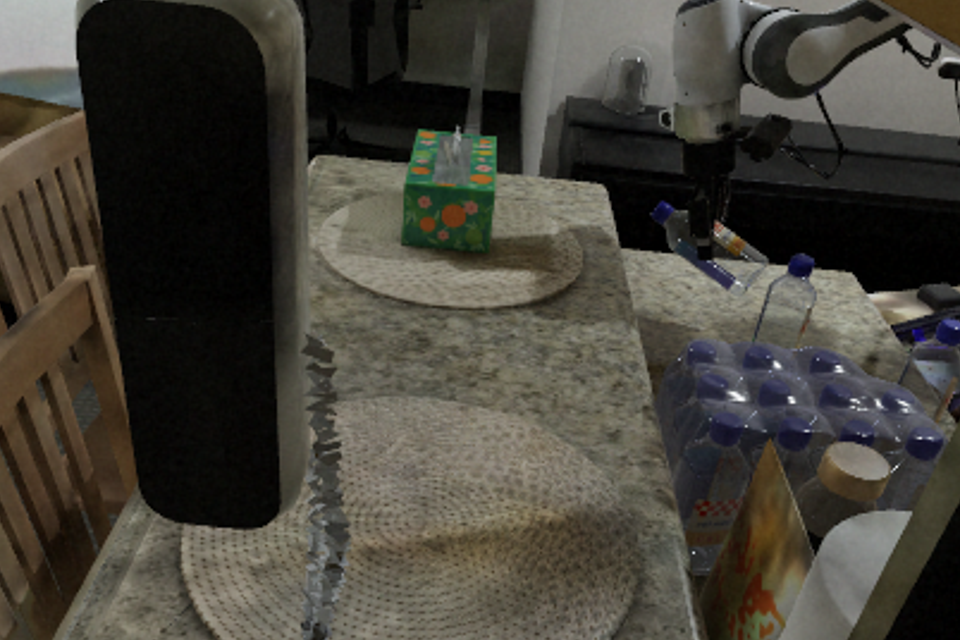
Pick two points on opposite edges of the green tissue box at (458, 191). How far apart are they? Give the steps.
True span ≈ 12.1 cm
Opposite edges: (403, 186), (494, 195)
Apparent span = √((494 − 403)² + (195 − 186)²) = 91 px
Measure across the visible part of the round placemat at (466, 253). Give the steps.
True span ≈ 37.1 cm
Opposite edges: (317, 242), (584, 262)
Apparent span = √((584 − 317)² + (262 − 242)²) = 268 px
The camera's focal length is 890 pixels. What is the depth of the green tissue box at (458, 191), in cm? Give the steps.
Depth = focal length × true span ÷ apparent span = 890 × 12.1 ÷ 91 = 118.3 cm
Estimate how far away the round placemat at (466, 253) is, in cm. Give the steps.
Depth = focal length × true span ÷ apparent span = 890 × 37.1 ÷ 268 = 123.2 cm
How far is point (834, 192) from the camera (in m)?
2.267
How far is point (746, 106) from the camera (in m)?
2.569
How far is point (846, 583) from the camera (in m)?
0.539
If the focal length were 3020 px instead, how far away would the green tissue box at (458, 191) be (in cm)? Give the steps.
Depth = focal length × true span ÷ apparent span = 3020 × 12.1 ÷ 91 = 401.6 cm
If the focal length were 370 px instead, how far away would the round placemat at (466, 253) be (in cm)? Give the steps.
Depth = focal length × true span ÷ apparent span = 370 × 37.1 ÷ 268 = 51.2 cm
